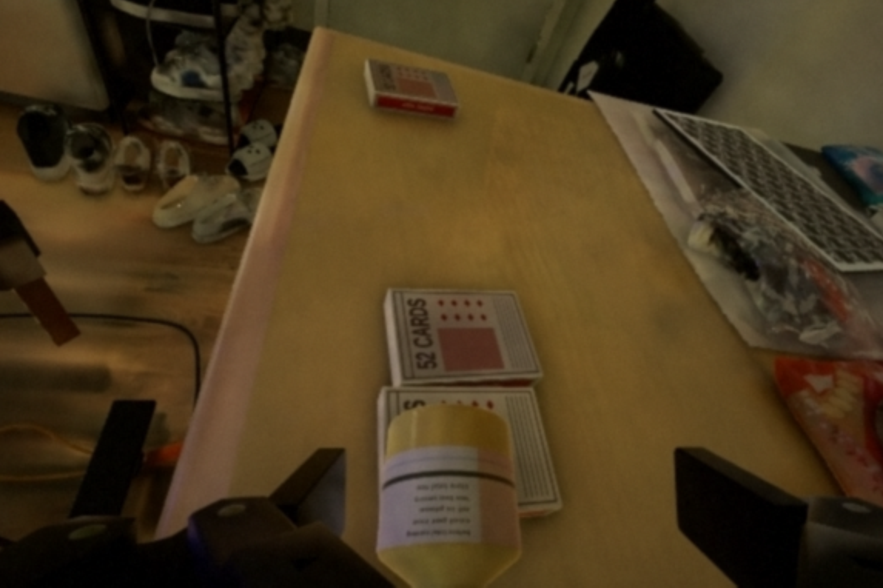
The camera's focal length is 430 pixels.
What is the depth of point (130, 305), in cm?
101.4
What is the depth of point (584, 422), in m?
0.274
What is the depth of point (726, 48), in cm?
106.5
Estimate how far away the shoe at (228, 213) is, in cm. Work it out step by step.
Actual size ≈ 10.1 cm
Edges: (220, 197), (237, 230)
Size in pixels = √((237 - 220)² + (230 - 197)²) = 37 px
Distance = focal length × actual size / size in pixels = 430 × 10.1 / 37 = 117.4 cm
